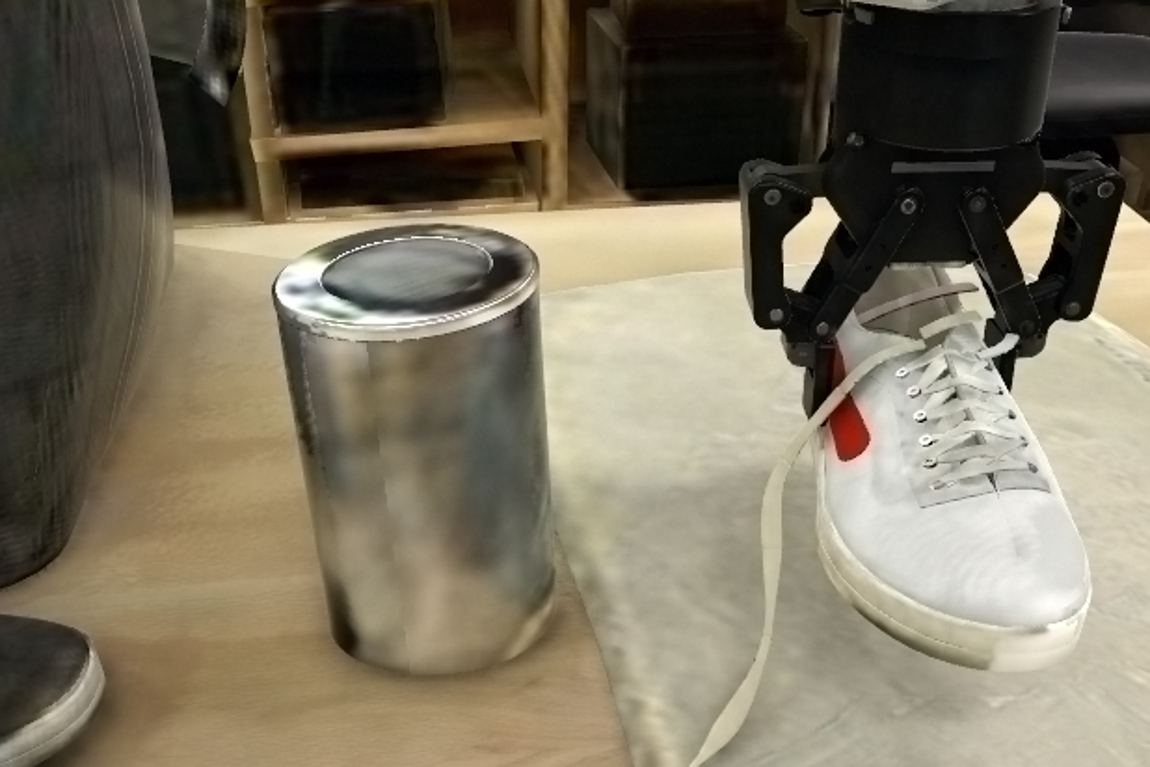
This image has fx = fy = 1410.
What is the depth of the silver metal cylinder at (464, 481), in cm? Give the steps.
Actual size ≈ 9.3 cm
Edges: (308, 502), (550, 471)
Apparent size = √((550 − 308)² + (502 − 471)²) = 244 px
Depth = focal length × actual size ÷ apparent size = 1410 × 9.3 ÷ 244 = 53.7 cm
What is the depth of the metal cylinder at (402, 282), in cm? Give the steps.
Actual size ≈ 9.5 cm
Edges: (271, 297), (539, 267)
Apparent size = √((539 − 271)² + (297 − 267)²) = 270 px
Depth = focal length × actual size ÷ apparent size = 1410 × 9.5 ÷ 270 = 49.6 cm
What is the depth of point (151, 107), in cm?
64.0
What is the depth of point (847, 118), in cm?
50.1
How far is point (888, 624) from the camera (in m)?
0.480
